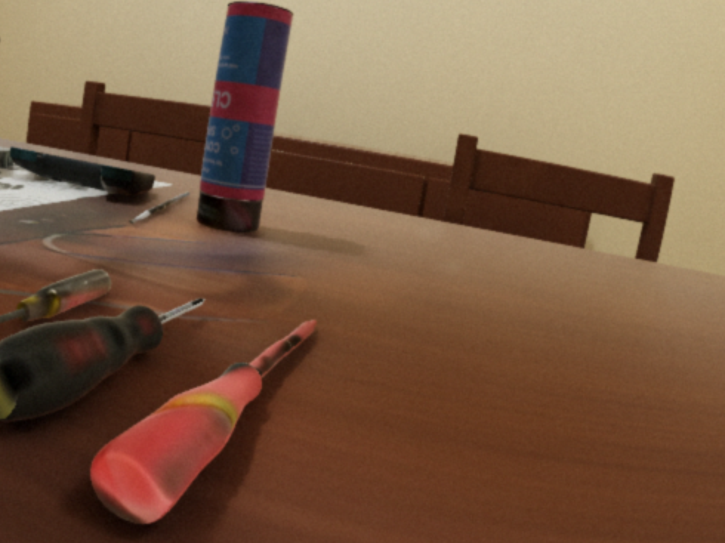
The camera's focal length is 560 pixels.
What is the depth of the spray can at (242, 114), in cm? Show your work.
Real size ≈ 17.6 cm
Edge pixels: (224, 230), (261, 3)
Size in pixels = √((261 − 224)² + (230 − 3)²) = 230 px
Distance from the camera = focal length × real size ÷ size in pixels = 560 × 17.6 ÷ 230 = 42.9 cm
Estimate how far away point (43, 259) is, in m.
0.272
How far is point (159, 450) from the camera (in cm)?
10.4
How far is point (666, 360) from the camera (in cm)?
26.7
